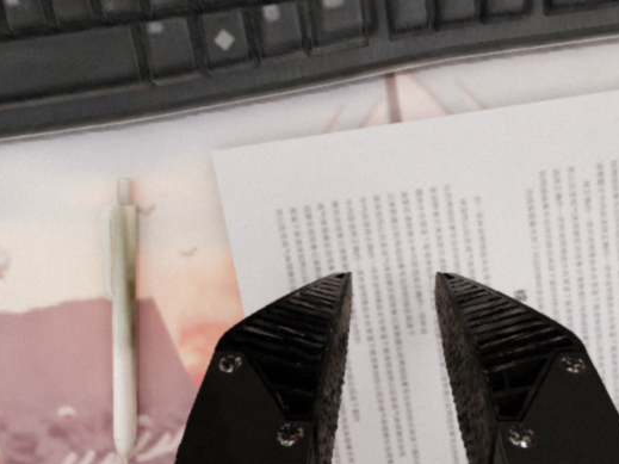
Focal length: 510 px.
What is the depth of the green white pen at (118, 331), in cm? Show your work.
True size ≈ 13.6 cm
Edges: (118, 178), (118, 455)
Apparent size = 455 − 178 = 277 px
Distance from the camera = focal length × true size / apparent size = 510 × 13.6 / 277 = 25.0 cm
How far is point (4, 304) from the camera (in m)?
0.245
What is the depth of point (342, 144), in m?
0.222
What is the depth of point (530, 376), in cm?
11.2
